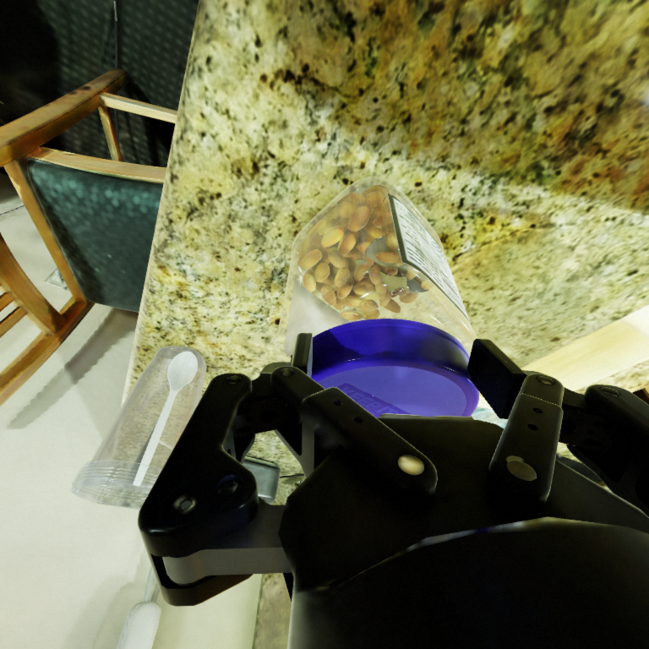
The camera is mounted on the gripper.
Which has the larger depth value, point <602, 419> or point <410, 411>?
Point <410, 411>.
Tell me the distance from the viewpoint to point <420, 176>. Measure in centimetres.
Close to 25.0 centimetres.
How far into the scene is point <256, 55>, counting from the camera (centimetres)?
It's roughly 19.8 centimetres from the lens.
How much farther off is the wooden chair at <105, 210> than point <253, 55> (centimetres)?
My estimate is 45.0 centimetres.
